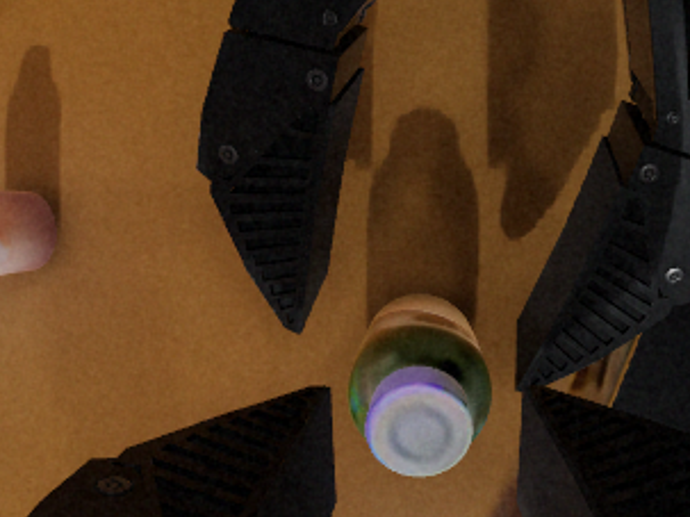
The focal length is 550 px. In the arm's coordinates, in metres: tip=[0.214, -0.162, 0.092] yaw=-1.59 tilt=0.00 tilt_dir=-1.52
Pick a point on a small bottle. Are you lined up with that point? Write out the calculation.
Small bottle: pixel (411, 335)
Where the gripper would land: (426, 438)
Error right in the image ≈ -0.003 m
Error up in the image ≈ 0.018 m
Image right, in the arm's axes = (cos(yaw), sin(yaw)) = (cos(-1.59), sin(-1.59)) = (-0.019, -1.000)
Image up, in the arm's axes = (-sin(yaw), cos(yaw)) = (1.000, -0.019)
Move = error right * image right + error up * image up = -0.003 * (-0.019, -1.000) + 0.018 * (1.000, -0.019) = (0.018, 0.003) m
Goal = tip + move = (0.214, -0.162) + (0.018, 0.003) = (0.232, -0.159) m
Length of the move = sqrt(0.018^2 + 0.003^2) = 0.018 m
Lined up (within 0.02 m)? 0.018 < 0.02, so yes
